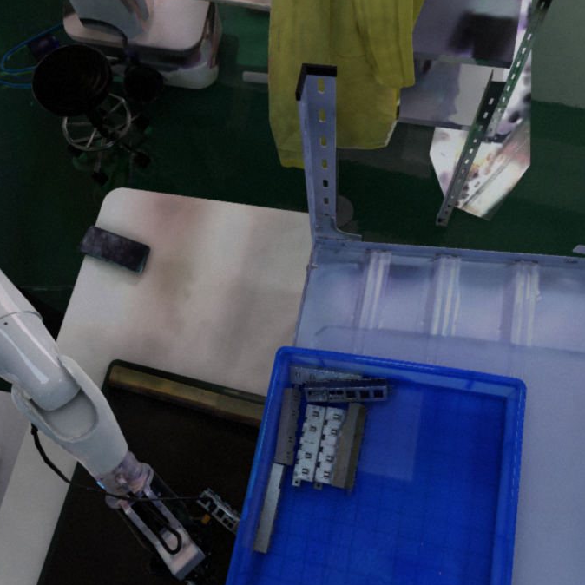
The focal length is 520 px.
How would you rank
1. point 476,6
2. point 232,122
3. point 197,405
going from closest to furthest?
point 197,405
point 476,6
point 232,122

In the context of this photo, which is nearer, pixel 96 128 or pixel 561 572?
pixel 561 572

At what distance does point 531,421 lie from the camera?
736mm

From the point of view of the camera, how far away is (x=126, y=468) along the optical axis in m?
0.693

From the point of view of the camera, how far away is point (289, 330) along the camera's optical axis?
1.176 metres

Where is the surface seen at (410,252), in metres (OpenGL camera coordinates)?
(0.198, 0.066, -0.876)

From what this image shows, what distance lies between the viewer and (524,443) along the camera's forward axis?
2.385ft

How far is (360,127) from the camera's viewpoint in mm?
1400

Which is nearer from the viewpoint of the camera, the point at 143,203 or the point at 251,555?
the point at 251,555

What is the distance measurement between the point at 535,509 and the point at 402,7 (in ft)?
2.911

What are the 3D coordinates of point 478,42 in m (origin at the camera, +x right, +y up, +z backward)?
(0.609, 0.813, -1.762)

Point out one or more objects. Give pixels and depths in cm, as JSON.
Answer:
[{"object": "phone", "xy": [132, 258], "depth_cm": 126.2}]

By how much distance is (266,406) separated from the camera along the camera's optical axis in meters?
0.751

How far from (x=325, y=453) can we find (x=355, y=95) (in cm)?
89.6

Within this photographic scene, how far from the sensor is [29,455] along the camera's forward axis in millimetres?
1119

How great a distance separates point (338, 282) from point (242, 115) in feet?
5.013

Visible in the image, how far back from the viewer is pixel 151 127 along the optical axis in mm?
2219

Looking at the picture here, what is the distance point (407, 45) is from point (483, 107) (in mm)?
382
